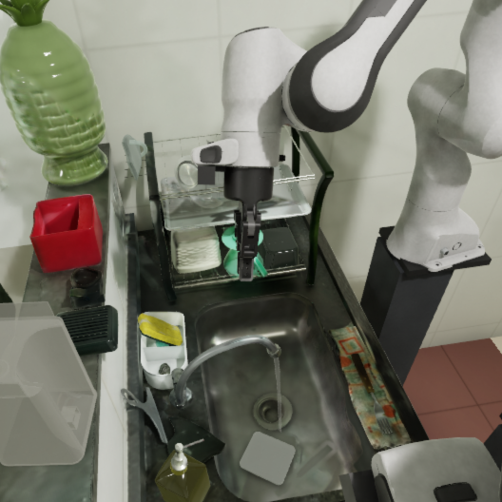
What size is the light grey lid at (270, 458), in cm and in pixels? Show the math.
Actual span: about 10.4 cm
Edges: (247, 447), (288, 467)
Span in the image = sqrt((288 - 247)^2 + (467 - 447)^2) = 46 px
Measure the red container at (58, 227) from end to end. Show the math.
Actual span: about 14.4 cm
Edges: (60, 197), (72, 268)
Span in the image = sqrt((72 - 60)^2 + (268 - 197)^2) = 72 px
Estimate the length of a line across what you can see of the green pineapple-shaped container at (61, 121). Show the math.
Actual span: about 19.5 cm
Edges: (11, 117), (96, 84)
Span in the image = sqrt((96 - 11)^2 + (117 - 84)^2) = 91 px
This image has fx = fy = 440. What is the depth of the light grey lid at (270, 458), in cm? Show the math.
Depth = focal length * actual span / span in the image = 440 * 10.4 / 46 = 99.5 cm
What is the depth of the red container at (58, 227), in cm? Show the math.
Depth = focal length * actual span / span in the image = 440 * 14.4 / 72 = 88.0 cm
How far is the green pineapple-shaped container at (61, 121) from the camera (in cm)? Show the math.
Depth = focal length * actual span / span in the image = 440 * 19.5 / 91 = 94.3 cm
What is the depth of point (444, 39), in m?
1.150
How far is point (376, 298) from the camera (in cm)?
120.7
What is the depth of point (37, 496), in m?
0.554
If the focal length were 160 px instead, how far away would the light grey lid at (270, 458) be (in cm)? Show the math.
Depth = focal length * actual span / span in the image = 160 * 10.4 / 46 = 36.2 cm
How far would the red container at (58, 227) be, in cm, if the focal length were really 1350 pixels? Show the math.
Depth = focal length * actual span / span in the image = 1350 * 14.4 / 72 = 270.0 cm
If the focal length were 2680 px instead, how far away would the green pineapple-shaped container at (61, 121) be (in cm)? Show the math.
Depth = focal length * actual span / span in the image = 2680 * 19.5 / 91 = 574.3 cm
